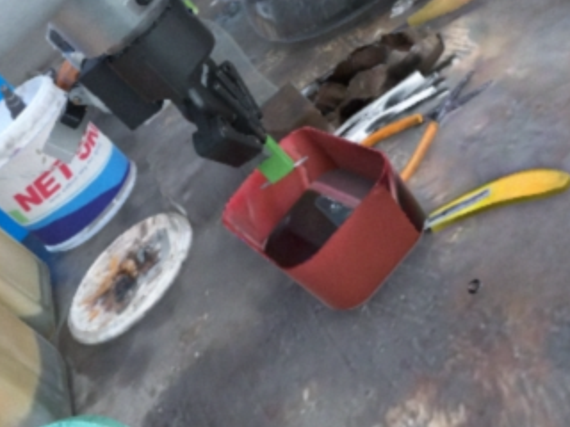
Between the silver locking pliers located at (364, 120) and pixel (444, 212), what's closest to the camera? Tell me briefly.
Pixel (444, 212), it seems.
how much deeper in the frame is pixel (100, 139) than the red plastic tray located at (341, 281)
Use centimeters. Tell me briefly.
By about 55.0 centimetres.
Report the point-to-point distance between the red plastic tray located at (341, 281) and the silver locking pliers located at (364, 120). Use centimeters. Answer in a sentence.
That's roughly 26.0 centimetres.
